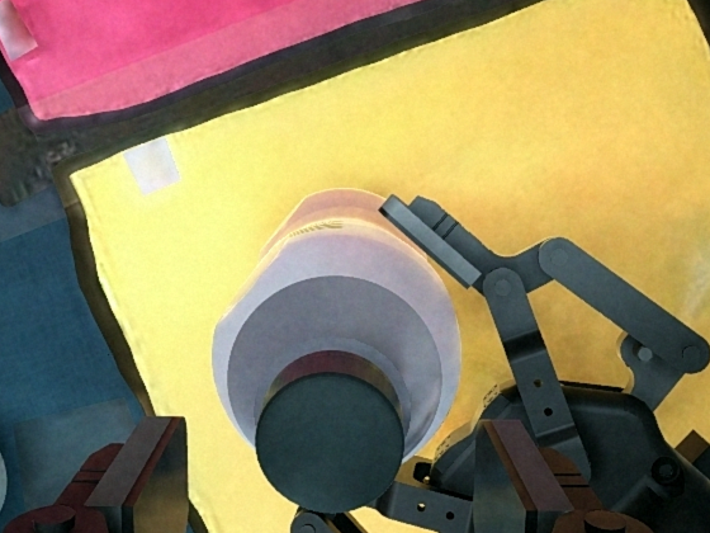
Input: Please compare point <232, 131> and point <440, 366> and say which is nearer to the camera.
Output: Going with point <440, 366>.
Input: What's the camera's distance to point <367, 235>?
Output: 22.3 centimetres or so.
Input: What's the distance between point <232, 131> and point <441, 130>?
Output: They're about 8.8 centimetres apart.
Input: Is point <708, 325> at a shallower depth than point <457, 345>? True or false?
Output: False.
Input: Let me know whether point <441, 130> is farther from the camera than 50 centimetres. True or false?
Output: False.
